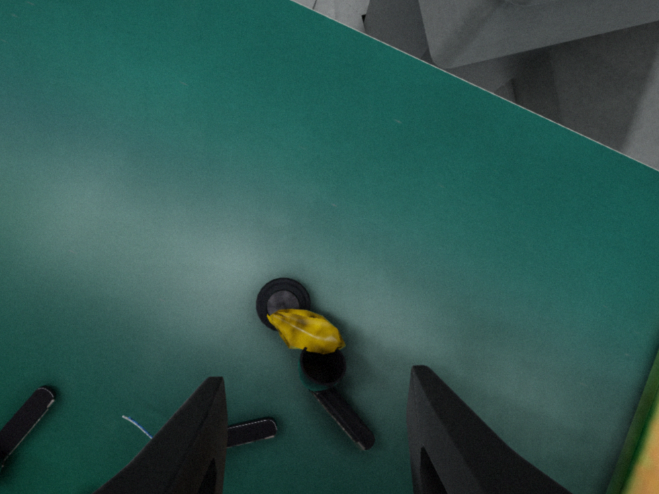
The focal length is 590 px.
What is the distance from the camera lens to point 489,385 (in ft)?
0.58

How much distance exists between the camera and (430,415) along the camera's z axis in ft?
0.31

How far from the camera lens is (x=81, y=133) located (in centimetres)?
17.0

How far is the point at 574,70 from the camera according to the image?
1.782 ft

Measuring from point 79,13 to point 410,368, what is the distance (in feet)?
0.46

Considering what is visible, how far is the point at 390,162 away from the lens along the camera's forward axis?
6.82 inches

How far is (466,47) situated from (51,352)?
248 millimetres

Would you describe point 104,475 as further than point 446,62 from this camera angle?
No

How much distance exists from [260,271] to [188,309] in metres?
0.02

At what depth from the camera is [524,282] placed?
0.18m

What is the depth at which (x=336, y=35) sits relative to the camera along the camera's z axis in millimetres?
171

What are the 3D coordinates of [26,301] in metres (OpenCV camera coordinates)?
(-0.089, 0.016, 0.171)

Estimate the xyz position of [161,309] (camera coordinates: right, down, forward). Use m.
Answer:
(-0.049, 0.018, 0.173)

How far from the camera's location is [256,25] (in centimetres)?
17.0

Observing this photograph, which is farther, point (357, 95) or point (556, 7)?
point (556, 7)

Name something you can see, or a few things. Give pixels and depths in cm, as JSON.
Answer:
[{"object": "black round cup", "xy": [289, 306], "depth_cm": 16.8}]

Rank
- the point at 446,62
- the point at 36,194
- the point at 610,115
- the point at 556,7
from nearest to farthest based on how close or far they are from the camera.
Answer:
1. the point at 36,194
2. the point at 556,7
3. the point at 446,62
4. the point at 610,115
